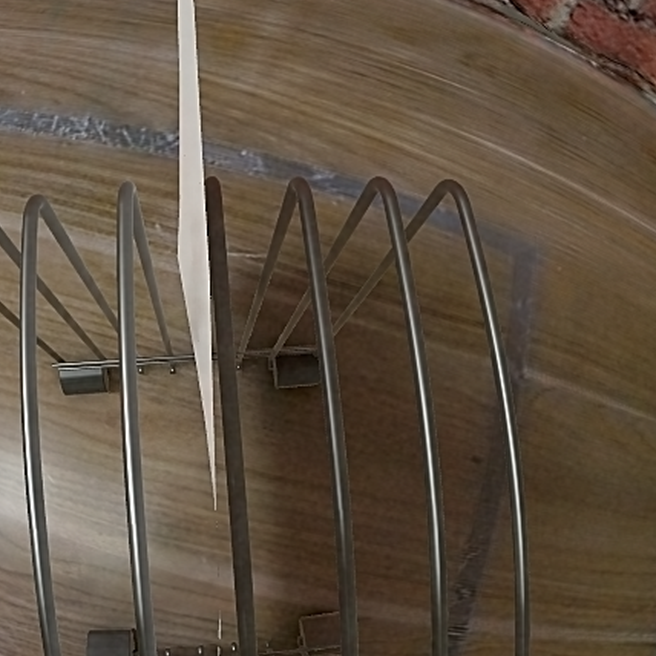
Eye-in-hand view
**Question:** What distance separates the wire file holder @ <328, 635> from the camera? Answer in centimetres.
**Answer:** Around 26.3 centimetres.

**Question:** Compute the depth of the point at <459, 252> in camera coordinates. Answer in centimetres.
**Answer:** 35.9 centimetres or so.

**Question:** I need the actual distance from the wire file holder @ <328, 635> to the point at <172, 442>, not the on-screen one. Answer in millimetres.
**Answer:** 146 millimetres

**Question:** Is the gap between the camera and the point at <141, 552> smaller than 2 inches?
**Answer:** Nope

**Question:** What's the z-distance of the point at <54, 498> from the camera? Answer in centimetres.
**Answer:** 26.3 centimetres.

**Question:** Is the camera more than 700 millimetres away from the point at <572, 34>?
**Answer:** Nope

